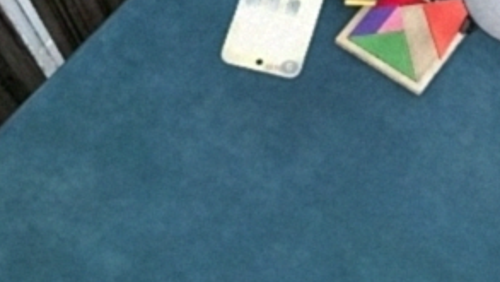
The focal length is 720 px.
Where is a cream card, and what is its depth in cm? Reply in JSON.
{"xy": [285, 2], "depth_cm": 88.7}
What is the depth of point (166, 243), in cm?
77.0
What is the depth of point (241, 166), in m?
0.80
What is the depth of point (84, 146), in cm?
81.7
